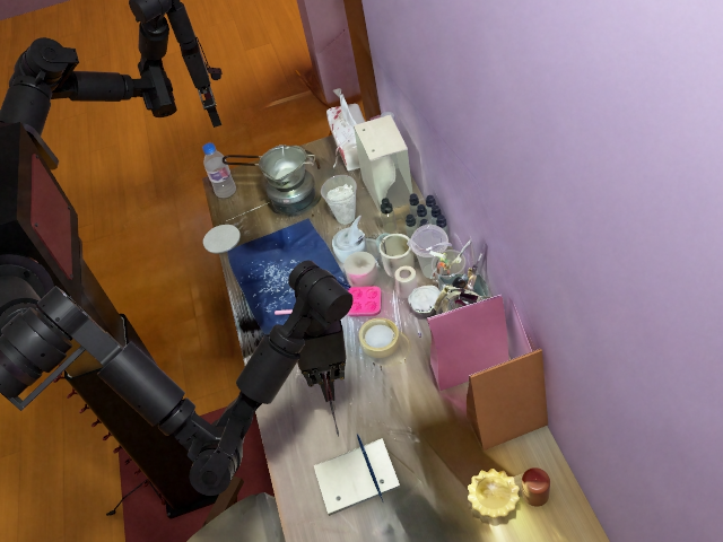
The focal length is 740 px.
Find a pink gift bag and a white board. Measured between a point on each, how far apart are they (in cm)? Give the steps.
Pink gift bag: at (485, 348), depth ≈ 152.9 cm
White board: at (350, 490), depth ≈ 144.0 cm
Difference in the image plane ≈ 38.7 cm
Depth difference = 152.9 - 144.0 = 8.9 cm
Straight-line distance = sqrt(difference in the image plane^2 + depth difference^2) = sqrt(38.7^2 + 8.9^2) = 39.7 cm
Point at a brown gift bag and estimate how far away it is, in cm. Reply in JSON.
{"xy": [513, 403], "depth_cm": 141.1}
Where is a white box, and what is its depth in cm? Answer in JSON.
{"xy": [397, 190], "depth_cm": 191.6}
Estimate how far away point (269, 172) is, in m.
1.981
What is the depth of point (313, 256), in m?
1.883
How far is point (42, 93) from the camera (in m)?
1.648
